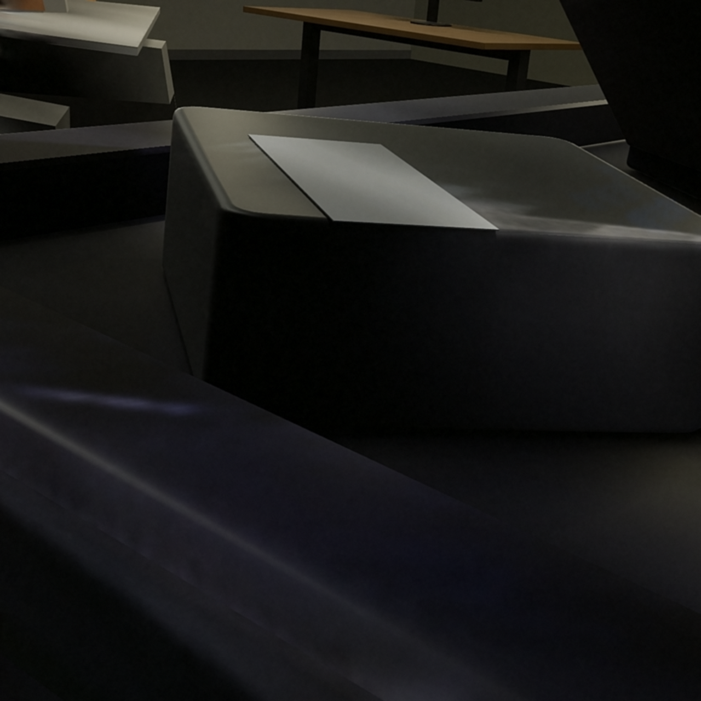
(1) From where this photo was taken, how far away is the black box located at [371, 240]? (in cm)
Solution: 23.8
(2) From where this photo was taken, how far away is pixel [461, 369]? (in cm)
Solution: 25.4
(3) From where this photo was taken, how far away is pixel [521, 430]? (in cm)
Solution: 26.7
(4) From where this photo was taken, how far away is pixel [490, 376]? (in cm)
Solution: 25.6
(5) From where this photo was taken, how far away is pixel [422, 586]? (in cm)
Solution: 16.1
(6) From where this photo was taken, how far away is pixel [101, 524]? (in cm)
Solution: 17.6
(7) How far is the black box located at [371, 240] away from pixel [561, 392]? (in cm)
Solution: 5.7
